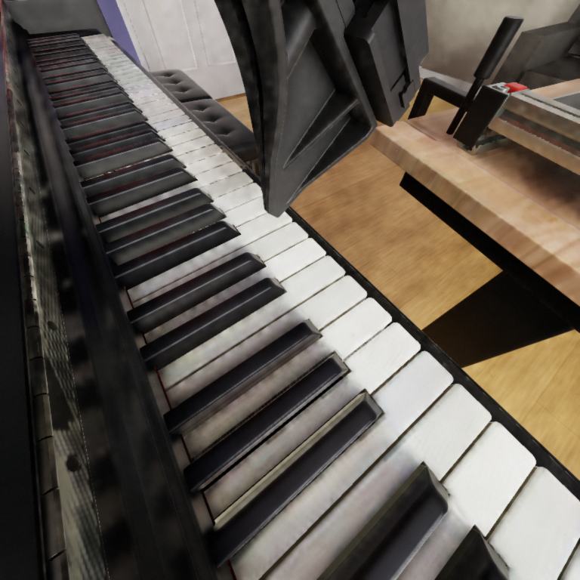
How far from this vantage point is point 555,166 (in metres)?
0.344

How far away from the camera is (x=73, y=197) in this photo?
0.184 metres

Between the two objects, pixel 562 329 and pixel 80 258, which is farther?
pixel 562 329

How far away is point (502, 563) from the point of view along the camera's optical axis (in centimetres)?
9.1

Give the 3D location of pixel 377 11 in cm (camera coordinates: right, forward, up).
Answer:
(3.1, 7.7, 9.7)

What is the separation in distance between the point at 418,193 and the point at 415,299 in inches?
29.52

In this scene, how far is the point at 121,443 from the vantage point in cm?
8.9

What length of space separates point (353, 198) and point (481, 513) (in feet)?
5.016

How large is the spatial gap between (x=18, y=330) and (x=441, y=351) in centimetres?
21.9

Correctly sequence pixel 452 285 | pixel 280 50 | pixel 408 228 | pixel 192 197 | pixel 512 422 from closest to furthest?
pixel 280 50
pixel 512 422
pixel 192 197
pixel 452 285
pixel 408 228

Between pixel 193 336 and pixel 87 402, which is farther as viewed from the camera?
pixel 193 336

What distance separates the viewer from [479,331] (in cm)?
39.8

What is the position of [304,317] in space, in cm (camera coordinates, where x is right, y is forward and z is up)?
(1.0, 15.1, -1.9)

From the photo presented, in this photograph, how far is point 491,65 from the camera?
31.2 centimetres

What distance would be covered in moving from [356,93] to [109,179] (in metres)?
0.233

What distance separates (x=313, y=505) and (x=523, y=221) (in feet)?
1.253

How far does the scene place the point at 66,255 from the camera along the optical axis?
13.5 centimetres

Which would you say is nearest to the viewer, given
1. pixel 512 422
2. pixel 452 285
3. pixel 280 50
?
pixel 280 50

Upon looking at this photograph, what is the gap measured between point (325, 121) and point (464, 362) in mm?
531

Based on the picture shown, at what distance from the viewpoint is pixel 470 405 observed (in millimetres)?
123

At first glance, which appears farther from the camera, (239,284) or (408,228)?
(408,228)

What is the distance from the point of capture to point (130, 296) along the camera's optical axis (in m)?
0.160

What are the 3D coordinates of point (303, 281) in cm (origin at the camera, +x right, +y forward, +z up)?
(1.1, 16.6, 0.7)
